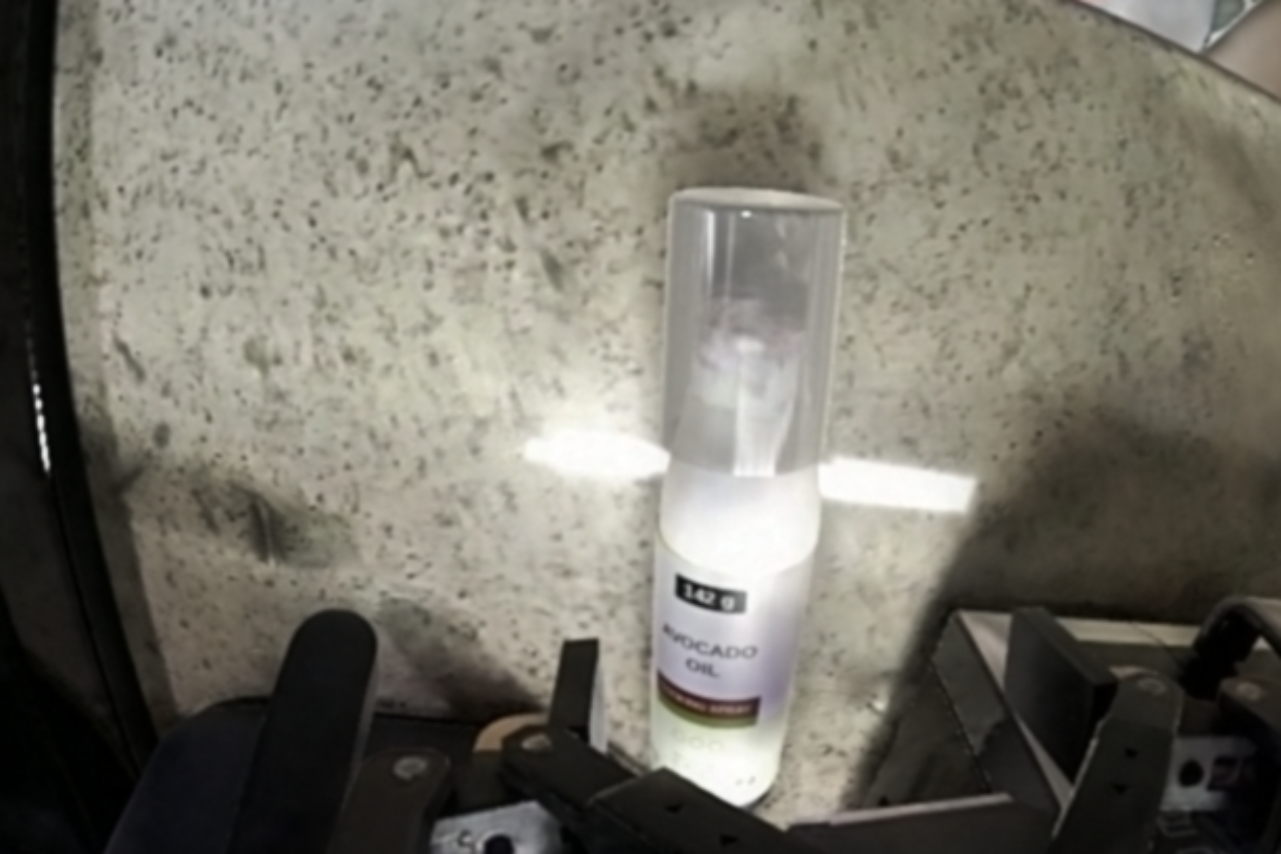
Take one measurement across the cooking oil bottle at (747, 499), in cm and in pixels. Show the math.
Actual size ≈ 5.0 cm
Endpoints: (661, 493), (822, 505)
Size in the image = √((822 - 661)² + (505 - 493)²) = 161 px
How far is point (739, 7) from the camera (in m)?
0.206
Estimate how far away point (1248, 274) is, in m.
0.249
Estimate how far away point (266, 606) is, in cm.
30.5
